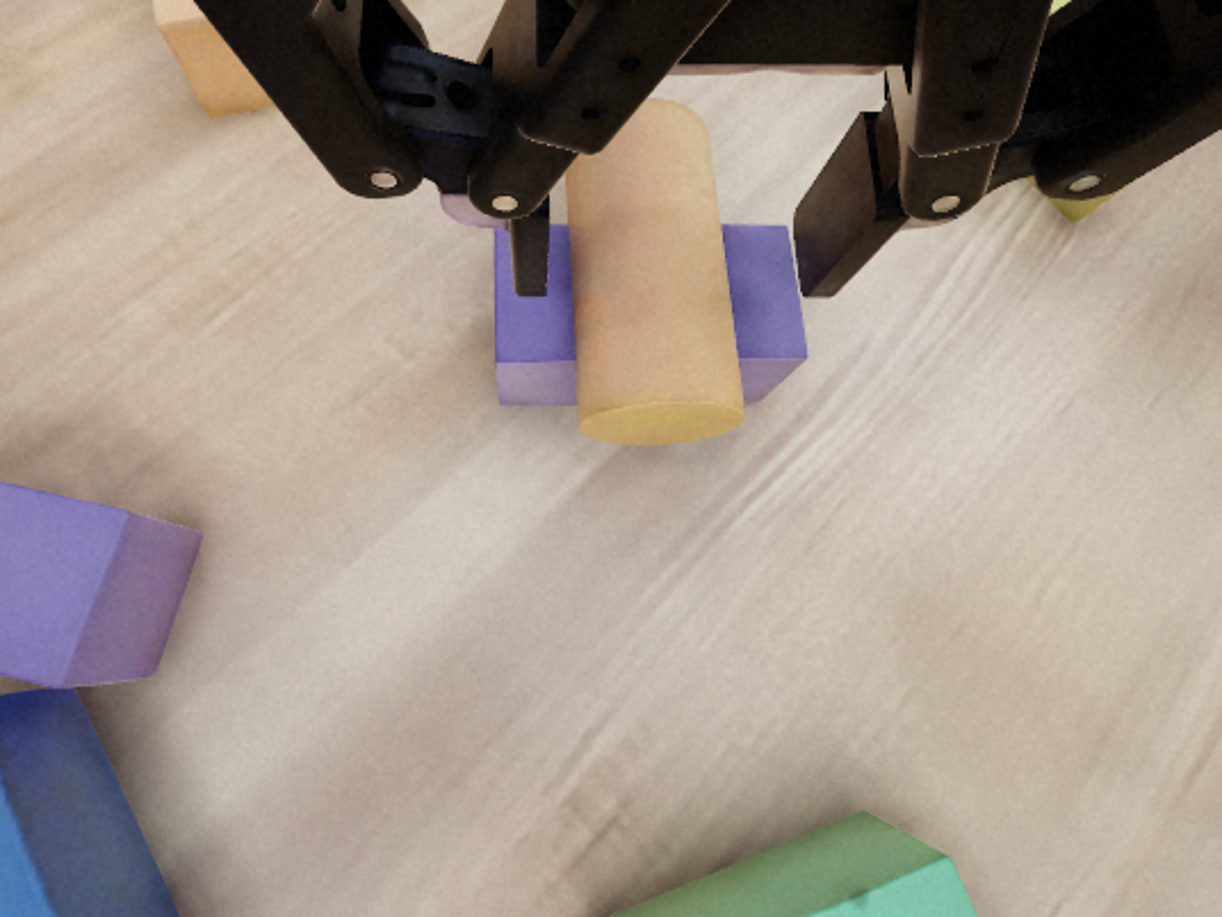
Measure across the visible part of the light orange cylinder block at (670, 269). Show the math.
True span ≈ 3.5 cm
Endpoints: (572, 282), (724, 263)
Apparent span = sqrt((724 - 572)^2 + (282 - 263)^2) = 153 px
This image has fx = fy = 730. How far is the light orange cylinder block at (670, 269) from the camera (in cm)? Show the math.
Distance from the camera = focal length * true span / apparent span = 730 * 3.5 / 153 = 16.7 cm
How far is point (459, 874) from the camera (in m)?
0.173
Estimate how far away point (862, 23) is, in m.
0.085
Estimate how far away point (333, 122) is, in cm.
9.8
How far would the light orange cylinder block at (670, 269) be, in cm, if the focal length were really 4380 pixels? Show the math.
Distance from the camera = focal length * true span / apparent span = 4380 * 3.5 / 153 = 100.2 cm
